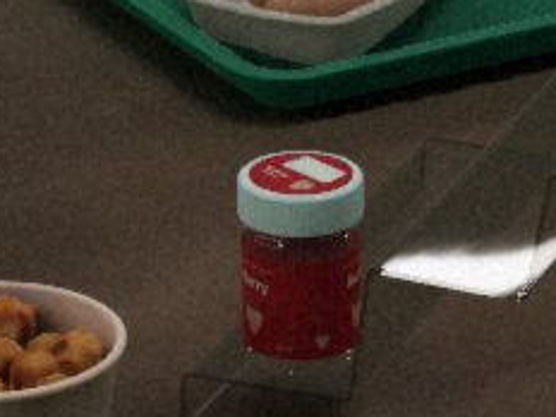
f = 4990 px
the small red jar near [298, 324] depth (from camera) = 2.16 metres
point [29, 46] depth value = 2.61 metres
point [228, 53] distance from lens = 2.52 metres
